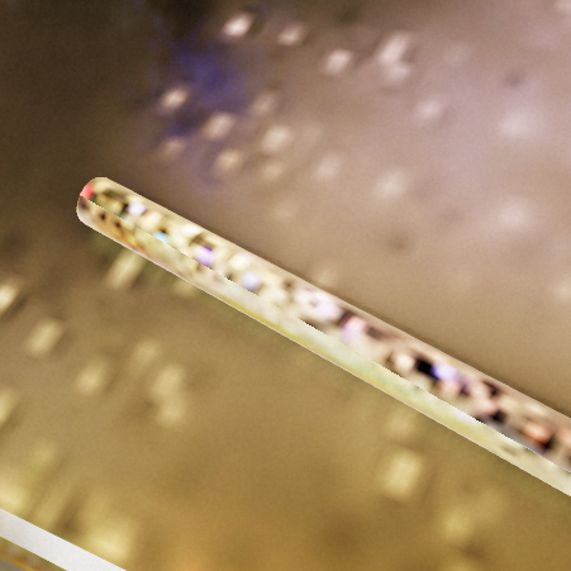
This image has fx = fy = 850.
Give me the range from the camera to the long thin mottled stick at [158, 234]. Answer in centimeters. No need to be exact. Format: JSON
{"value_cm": 15}
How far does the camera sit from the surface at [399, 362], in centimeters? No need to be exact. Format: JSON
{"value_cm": 14}
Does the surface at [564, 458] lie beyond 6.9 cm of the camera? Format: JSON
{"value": true}
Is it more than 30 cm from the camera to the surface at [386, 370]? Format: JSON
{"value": false}
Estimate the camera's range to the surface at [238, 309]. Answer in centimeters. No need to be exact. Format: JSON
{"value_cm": 15}
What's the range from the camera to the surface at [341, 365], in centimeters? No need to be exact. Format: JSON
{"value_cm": 14}
